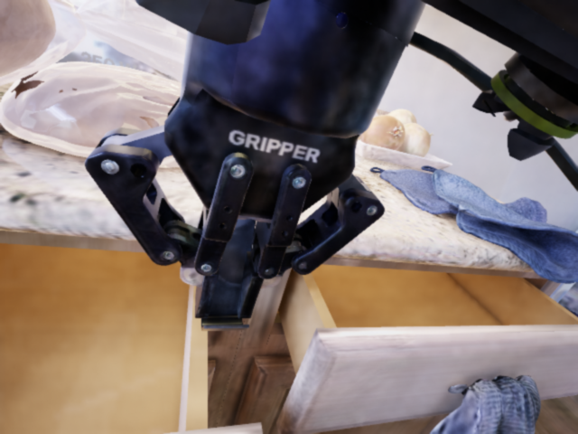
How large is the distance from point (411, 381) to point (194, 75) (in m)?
0.317

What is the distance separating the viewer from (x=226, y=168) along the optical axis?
0.110 metres

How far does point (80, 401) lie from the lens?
24.6 cm

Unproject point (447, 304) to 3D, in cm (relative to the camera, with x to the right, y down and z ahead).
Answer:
(28.9, 15.9, 52.4)

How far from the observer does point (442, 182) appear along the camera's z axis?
1.592 ft

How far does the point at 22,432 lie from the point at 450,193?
22.18 inches

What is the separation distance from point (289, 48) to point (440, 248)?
1.016 ft

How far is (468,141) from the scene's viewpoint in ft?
3.488

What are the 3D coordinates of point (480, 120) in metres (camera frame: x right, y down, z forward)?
(0.689, -0.345, 1.033)

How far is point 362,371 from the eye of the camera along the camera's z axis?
0.823ft

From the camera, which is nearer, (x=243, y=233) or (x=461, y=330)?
(x=243, y=233)

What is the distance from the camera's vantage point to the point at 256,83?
0.081 meters

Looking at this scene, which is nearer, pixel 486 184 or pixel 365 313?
pixel 365 313

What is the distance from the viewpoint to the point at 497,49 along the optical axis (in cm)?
91.7

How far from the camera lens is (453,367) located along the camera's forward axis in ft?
0.947

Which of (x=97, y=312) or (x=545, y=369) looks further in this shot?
(x=545, y=369)

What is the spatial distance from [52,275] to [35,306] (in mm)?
51
